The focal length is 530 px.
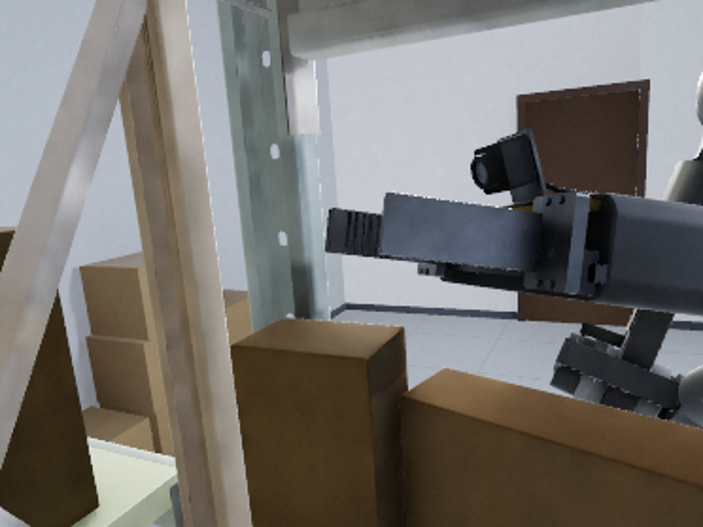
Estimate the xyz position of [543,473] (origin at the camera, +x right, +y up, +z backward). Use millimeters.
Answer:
(86, -95, -240)

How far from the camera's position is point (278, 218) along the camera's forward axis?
374 millimetres

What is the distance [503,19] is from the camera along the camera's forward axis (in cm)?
27.1

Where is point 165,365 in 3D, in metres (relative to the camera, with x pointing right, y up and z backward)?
(-0.145, -0.080, -0.409)

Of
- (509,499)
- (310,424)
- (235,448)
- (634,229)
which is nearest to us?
(634,229)

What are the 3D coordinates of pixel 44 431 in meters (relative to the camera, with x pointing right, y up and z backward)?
(-0.213, -0.117, -0.362)

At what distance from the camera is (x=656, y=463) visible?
0.21 m

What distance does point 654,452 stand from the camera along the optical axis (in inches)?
8.74

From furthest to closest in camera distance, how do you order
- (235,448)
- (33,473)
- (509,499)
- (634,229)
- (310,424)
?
(235,448), (33,473), (310,424), (509,499), (634,229)

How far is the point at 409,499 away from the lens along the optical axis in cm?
30.0

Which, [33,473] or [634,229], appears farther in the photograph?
[33,473]

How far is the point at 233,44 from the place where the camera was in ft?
1.08

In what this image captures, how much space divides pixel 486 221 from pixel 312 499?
18.5cm

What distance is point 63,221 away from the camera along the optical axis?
11.59 inches

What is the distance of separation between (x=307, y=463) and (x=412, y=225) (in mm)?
159

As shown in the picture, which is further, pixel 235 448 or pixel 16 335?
pixel 235 448

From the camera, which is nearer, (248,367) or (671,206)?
(671,206)

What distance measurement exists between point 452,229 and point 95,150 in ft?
0.74

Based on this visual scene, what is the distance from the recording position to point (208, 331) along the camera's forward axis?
15.46 inches

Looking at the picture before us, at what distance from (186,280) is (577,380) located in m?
0.48

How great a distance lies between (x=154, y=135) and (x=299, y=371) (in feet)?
0.77

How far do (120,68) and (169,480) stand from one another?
12.67 inches

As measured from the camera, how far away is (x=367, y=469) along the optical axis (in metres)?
0.27
